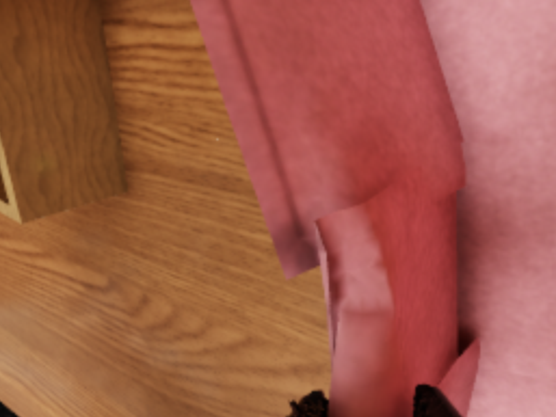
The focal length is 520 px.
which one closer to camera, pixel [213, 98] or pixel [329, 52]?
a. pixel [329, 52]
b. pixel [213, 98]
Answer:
a.
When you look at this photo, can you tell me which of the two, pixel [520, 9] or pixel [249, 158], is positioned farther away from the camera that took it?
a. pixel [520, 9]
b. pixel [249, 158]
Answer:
a.
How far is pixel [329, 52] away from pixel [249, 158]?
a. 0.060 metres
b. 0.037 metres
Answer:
b.
